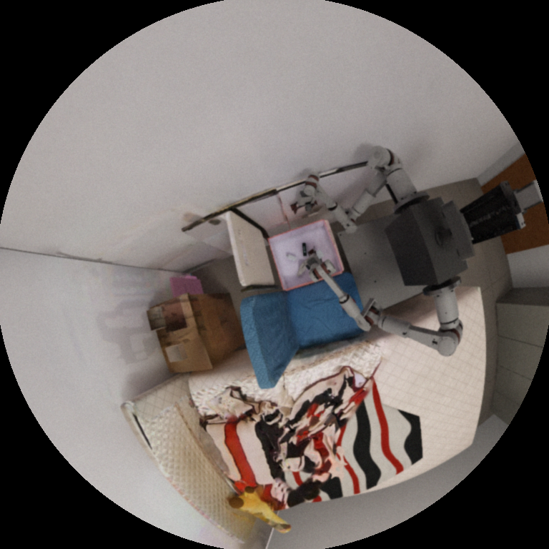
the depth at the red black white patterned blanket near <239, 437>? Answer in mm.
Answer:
around 861 millimetres
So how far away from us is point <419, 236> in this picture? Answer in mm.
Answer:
around 486 millimetres
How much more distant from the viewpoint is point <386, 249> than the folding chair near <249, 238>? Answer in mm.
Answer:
around 256 millimetres
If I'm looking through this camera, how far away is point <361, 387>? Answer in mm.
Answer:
around 830 millimetres
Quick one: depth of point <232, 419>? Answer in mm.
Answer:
around 941 millimetres
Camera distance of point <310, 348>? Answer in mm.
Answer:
around 1078 millimetres
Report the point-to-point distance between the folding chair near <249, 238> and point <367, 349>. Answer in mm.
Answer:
around 822 millimetres
